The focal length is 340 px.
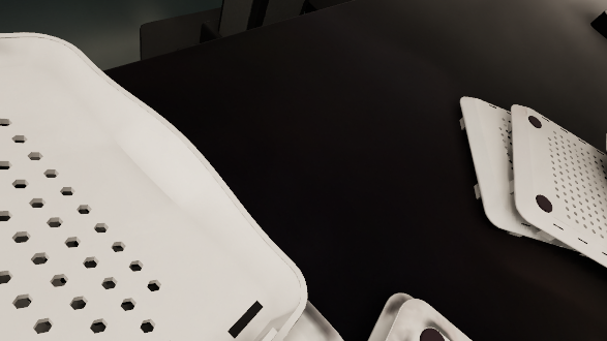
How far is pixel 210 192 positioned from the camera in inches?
3.42

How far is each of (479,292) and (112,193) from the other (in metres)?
0.157

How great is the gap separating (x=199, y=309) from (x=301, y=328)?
0.025 m

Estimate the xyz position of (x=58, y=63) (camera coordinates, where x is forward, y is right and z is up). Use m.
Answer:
(0.096, -0.065, 0.029)

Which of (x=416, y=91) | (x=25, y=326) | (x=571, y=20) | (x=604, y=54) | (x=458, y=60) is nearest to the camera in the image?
(x=25, y=326)

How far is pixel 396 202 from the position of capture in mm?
171

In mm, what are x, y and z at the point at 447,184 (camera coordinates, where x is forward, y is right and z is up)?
(190, 82, -8)

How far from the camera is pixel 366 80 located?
217 millimetres

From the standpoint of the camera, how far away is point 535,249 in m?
0.186

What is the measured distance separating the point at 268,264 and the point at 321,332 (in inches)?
0.84

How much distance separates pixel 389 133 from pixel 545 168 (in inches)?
3.70

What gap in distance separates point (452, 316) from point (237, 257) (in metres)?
0.111

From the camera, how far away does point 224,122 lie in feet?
0.532

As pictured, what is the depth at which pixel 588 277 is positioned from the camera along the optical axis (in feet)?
0.619

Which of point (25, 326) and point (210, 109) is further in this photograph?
point (210, 109)

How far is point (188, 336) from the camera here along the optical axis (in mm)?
68

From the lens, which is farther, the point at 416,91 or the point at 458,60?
the point at 458,60

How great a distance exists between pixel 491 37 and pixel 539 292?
9.96 inches

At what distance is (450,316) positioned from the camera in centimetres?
14.6

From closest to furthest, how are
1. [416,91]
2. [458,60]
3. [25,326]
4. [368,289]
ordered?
[25,326] < [368,289] < [416,91] < [458,60]

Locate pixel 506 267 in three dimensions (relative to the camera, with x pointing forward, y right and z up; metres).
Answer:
(0.172, 0.105, -0.050)

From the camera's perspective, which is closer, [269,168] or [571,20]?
[269,168]

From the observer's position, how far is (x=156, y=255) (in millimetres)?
75
